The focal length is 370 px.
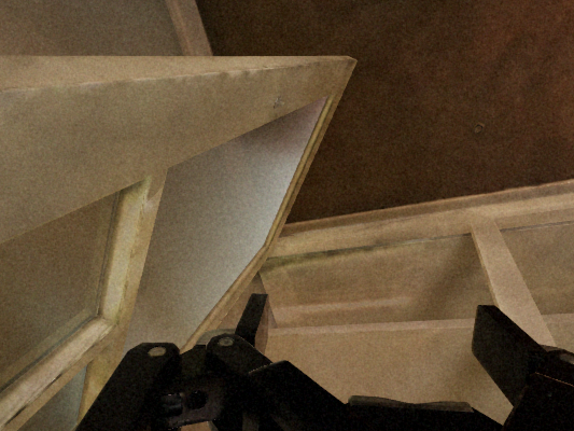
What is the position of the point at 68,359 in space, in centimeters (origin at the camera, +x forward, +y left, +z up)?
(21.9, 12.5, -8.3)

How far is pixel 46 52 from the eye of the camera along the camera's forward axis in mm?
529

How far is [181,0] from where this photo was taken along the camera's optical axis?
812 mm

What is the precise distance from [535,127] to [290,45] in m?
0.539

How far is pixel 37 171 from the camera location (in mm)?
126

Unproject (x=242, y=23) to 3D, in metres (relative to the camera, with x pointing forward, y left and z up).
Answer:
(0.830, 0.096, 0.423)

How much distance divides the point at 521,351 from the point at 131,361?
0.117 metres

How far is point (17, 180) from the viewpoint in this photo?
4.76 inches

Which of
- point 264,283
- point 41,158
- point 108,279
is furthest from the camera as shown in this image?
point 264,283

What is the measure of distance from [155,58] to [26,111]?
0.086 metres

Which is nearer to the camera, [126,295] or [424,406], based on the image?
[424,406]

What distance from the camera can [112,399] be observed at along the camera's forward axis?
0.085 m

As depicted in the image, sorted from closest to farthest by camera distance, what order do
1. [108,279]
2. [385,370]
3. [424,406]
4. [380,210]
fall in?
[424,406] → [108,279] → [385,370] → [380,210]

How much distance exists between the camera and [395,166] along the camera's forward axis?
0.843 m

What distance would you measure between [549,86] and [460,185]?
24.9cm

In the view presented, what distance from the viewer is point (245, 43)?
845 mm

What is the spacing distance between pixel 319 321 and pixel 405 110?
55.3 centimetres

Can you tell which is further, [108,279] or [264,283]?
[264,283]

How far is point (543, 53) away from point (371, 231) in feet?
1.574

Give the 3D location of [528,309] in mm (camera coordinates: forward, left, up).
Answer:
(473, -319, -125)

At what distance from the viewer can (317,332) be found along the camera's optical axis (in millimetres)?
605

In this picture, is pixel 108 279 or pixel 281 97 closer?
pixel 108 279

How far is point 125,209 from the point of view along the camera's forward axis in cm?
20.5
